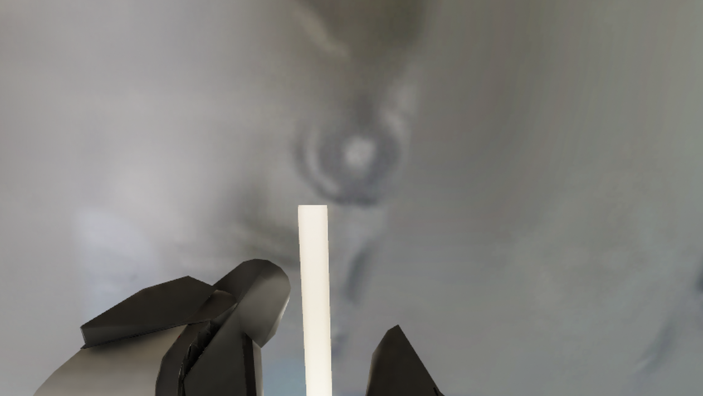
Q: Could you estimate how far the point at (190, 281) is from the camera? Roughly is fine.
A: 9 centimetres
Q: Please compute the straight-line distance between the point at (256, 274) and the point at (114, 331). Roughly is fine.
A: 2 centimetres
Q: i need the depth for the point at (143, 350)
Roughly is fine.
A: 8 centimetres
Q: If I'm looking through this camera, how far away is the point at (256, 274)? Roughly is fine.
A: 9 centimetres
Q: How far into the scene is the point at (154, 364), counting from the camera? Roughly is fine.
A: 8 centimetres
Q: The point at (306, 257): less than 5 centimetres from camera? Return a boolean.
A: false
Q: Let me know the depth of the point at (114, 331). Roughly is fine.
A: 8 centimetres
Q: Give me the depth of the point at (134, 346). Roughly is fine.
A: 8 centimetres
